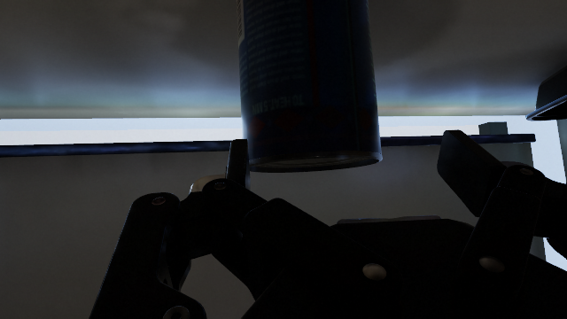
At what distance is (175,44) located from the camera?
29.2 centimetres

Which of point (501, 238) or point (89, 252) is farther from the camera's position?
point (89, 252)

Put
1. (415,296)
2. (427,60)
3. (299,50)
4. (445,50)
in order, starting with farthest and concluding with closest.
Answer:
(427,60) → (445,50) → (299,50) → (415,296)

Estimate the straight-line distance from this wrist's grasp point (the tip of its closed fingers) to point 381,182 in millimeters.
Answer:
416

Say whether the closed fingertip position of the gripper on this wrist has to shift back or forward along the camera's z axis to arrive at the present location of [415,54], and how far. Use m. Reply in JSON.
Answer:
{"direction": "forward", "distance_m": 0.169}

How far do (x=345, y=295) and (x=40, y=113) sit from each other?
0.53m

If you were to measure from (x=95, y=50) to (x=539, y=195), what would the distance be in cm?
31.5

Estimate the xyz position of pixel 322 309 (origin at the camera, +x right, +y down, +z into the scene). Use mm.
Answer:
(8, 31, 73)

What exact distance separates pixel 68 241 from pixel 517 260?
0.52 m

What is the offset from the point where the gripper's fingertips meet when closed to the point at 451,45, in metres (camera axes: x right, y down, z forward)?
(0.127, -0.095, 0.153)

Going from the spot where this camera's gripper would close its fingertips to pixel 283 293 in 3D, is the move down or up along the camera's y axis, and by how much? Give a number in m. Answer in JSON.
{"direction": "down", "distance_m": 0.038}

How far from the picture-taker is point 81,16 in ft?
0.80

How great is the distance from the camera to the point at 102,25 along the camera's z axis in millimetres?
255

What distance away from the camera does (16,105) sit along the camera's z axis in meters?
0.43

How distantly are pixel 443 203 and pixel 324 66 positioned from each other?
0.50m

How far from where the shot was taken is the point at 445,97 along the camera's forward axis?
1.653 feet

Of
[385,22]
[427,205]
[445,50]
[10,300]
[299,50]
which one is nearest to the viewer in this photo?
[299,50]

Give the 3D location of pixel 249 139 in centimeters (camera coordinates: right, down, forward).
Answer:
(-1.7, -1.0, 17.4)

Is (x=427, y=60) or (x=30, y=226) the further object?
(x=30, y=226)

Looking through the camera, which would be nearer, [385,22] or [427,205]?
[385,22]

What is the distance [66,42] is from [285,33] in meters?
0.21

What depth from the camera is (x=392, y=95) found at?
1.560ft

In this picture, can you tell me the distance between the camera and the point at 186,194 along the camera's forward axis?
1.646 feet

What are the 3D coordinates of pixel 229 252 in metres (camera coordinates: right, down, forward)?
(-0.018, 0.031, 0.118)

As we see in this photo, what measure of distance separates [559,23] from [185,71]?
0.33m

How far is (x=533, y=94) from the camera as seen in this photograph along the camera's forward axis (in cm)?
51.2

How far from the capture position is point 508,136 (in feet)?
2.03
